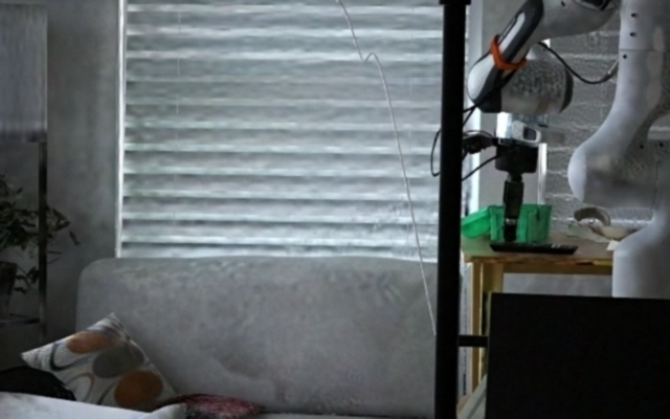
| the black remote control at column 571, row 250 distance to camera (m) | 3.66 |
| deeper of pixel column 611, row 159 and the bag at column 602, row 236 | bag at column 602, row 236 |
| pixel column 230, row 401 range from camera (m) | 4.87 |
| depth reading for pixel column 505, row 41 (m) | 3.58 |
